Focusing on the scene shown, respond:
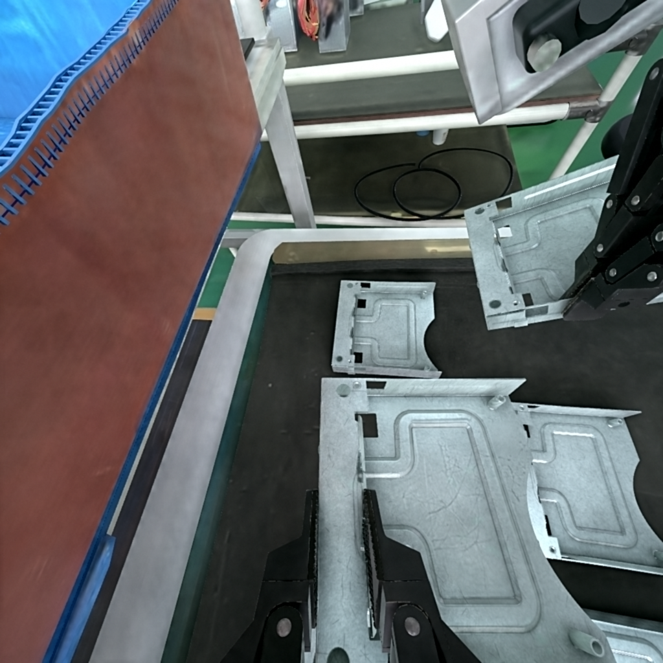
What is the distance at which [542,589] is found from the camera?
118 mm

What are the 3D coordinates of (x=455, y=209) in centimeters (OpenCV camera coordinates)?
(42.7, -42.0, 94.7)

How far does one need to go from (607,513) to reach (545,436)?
2.56 inches

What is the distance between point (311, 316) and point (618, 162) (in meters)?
0.284

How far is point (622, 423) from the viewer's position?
0.243 metres

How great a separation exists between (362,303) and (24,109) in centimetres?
33.0

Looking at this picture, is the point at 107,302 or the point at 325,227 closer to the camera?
the point at 107,302

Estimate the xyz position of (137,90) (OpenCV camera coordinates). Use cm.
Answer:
(-5.1, -6.3, 7.2)

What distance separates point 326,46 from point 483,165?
2.178ft

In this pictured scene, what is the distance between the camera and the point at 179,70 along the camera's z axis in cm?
9.0

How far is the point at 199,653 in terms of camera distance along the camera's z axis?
218mm

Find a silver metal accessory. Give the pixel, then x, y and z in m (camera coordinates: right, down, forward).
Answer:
[384, 346], at (0.062, 0.017, 0.323)

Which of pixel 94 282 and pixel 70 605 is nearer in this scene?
pixel 94 282

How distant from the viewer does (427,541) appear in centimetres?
12.8

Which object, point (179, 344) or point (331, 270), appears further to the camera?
point (331, 270)

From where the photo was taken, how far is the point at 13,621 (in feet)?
0.213

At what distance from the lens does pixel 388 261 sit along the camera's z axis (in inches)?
14.68

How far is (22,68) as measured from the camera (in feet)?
0.583
